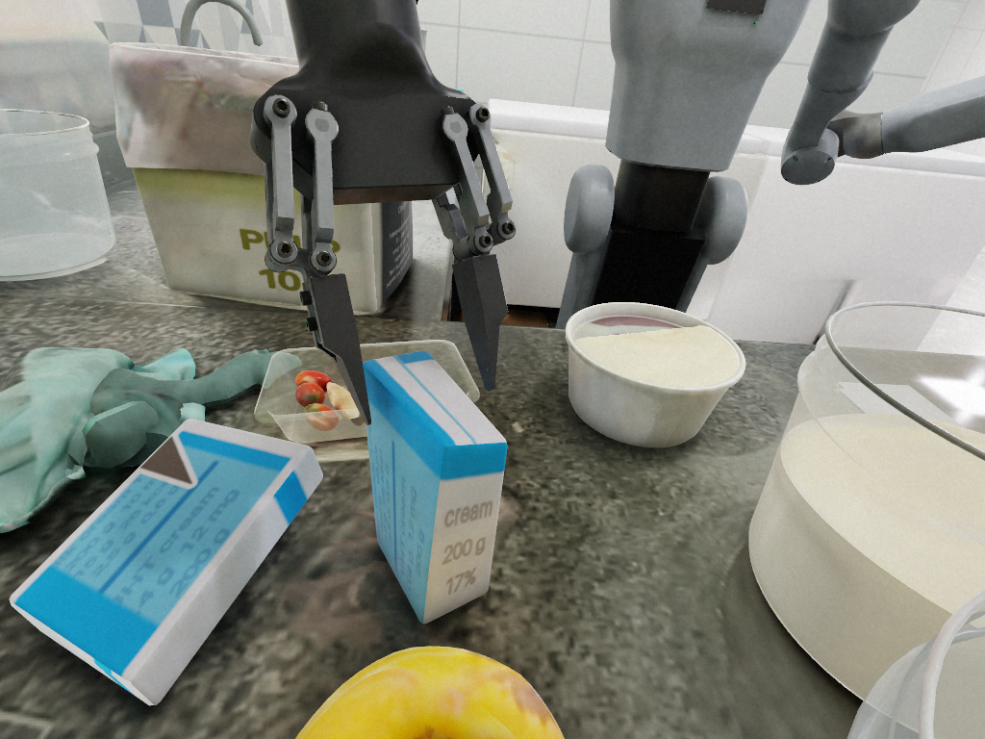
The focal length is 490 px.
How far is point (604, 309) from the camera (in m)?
0.434
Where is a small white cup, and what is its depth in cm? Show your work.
Location: (631, 392)
Endpoints: (568, 374), (742, 374)
Size in pixels = 742 - 568 = 174 px
Physical size ≈ 12.4 cm
Depth = focal length · physical size / size in pixels = 490 · 12.4 / 174 = 34.9 cm
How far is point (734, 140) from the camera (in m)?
0.691
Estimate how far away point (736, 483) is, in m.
0.350
